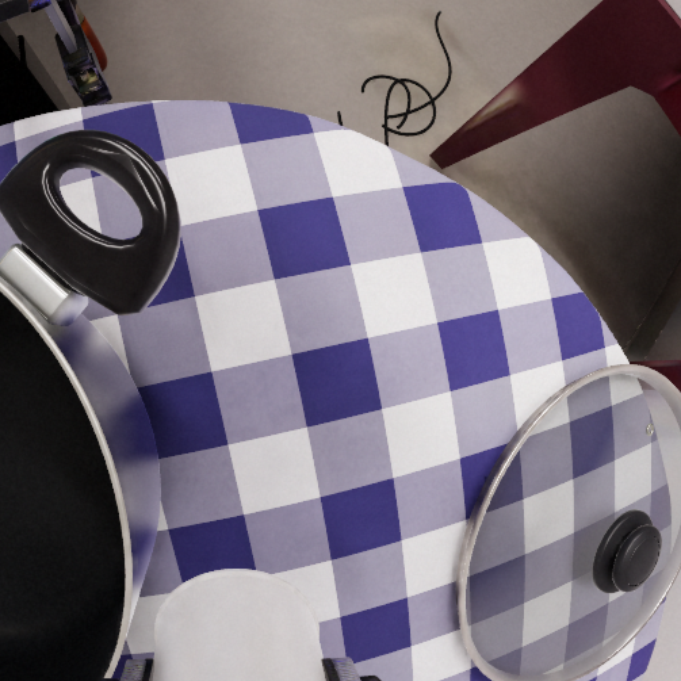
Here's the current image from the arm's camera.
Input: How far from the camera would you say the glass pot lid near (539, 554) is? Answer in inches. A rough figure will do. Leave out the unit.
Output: 10
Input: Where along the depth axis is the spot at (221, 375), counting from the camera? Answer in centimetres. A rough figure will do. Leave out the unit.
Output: 25
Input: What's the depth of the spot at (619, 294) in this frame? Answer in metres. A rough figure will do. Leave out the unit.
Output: 1.30
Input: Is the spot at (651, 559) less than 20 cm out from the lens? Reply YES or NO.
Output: NO
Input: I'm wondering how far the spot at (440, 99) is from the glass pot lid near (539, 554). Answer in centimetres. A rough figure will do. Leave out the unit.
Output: 121
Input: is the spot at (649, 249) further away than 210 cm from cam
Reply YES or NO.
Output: NO
